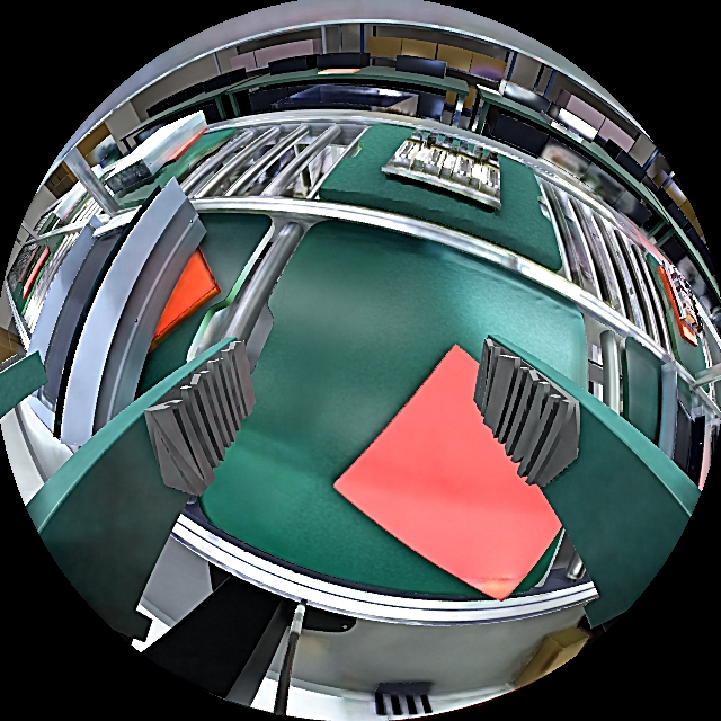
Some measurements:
Pick the nearer of the steel roller at (242, 186) and the white rectangular box at (194, 128).
=> The steel roller, by the look of it.
How far back from the lens is the spot at (109, 242)?
=> 0.248 m.
Find the distance between the spot at (222, 127) and the camera.
=> Depth: 0.565 m.
Of the two, the spot at (401, 544) and the spot at (254, 259), which one is farther back?
=> The spot at (254, 259) is the more distant one.
depth of the spot at (236, 279)
=> Close to 0.330 m.
